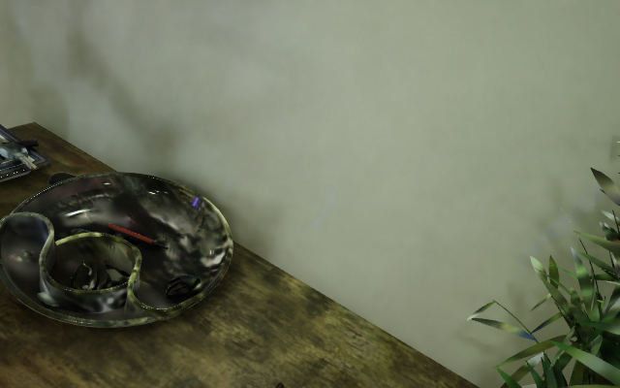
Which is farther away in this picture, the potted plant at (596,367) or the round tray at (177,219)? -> The round tray.
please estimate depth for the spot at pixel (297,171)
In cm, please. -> 63.6 cm.
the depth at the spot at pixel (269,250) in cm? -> 71.0 cm.
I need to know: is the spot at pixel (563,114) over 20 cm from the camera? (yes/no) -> Yes.
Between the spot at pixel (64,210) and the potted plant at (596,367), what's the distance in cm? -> 63.5 cm.
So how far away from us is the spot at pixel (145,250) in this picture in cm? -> 65.0 cm.
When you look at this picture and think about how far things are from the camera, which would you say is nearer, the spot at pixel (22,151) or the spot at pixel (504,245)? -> The spot at pixel (504,245).
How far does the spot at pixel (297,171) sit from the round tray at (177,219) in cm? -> 20.5 cm.
